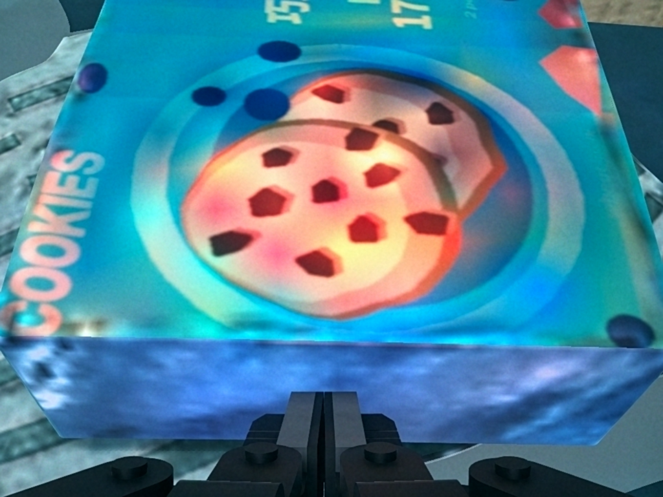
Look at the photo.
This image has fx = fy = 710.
the spot at pixel 349,230-the spot at pixel 250,21 closer to camera - the spot at pixel 349,230
more remote of the spot at pixel 230,241 and the spot at pixel 3,391 - the spot at pixel 3,391
straight-line distance the spot at pixel 250,21 to the spot at pixel 230,241 - 7.7 centimeters
spatial distance the spot at pixel 419,346 to the spot at pixel 349,230 - 3.0 centimeters
the spot at pixel 428,23 distance from lens - 19.6 centimeters
